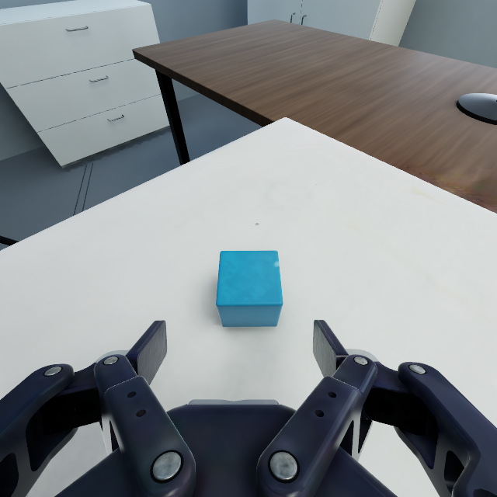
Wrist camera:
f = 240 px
Input: left or right for the spot at [491, 259]
(A) right
(B) left
Output: A
Input: For the fingertips, which is closer: the spot at [443, 293] or the blue cube @ [254, 274]?
(A) the blue cube @ [254, 274]
(B) the spot at [443, 293]
Output: A
Input: Lateral shift needed to align the end effector with the spot at [486, 392]?
(A) right: 18.7 cm
(B) left: 18.7 cm
Output: A
Input: distance from camera to the spot at [491, 259]?
(A) 25.5 cm
(B) 12.9 cm
(C) 100.2 cm
(D) 50.5 cm
Output: A
